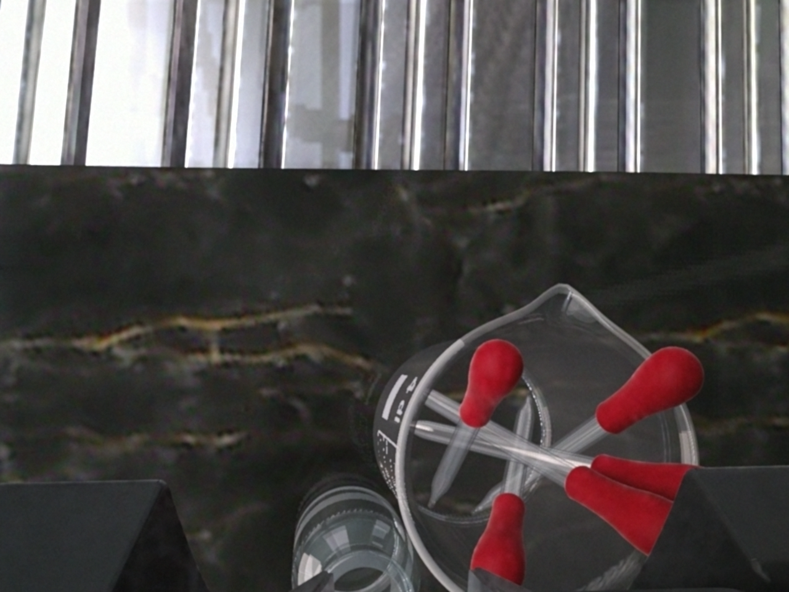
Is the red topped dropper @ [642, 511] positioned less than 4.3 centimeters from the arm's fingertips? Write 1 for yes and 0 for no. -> 0
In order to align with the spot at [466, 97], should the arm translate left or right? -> right
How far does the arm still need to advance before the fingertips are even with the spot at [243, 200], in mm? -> 175 millimeters
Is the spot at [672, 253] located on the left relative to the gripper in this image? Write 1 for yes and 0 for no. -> 0
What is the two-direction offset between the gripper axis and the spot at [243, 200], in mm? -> left: 61 millimeters, up: 27 millimeters
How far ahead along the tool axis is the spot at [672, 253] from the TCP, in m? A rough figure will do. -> 0.18 meters
